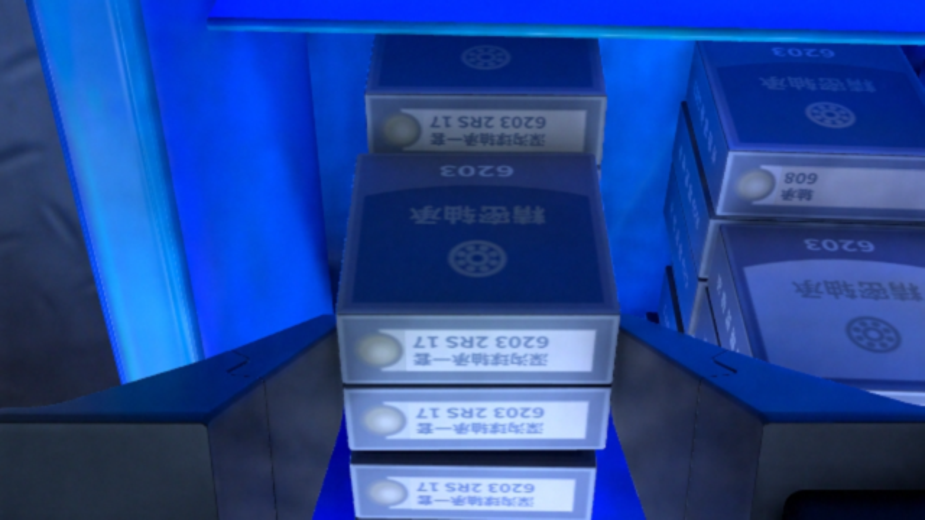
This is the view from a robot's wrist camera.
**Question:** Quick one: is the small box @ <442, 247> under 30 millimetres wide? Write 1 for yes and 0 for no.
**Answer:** 0

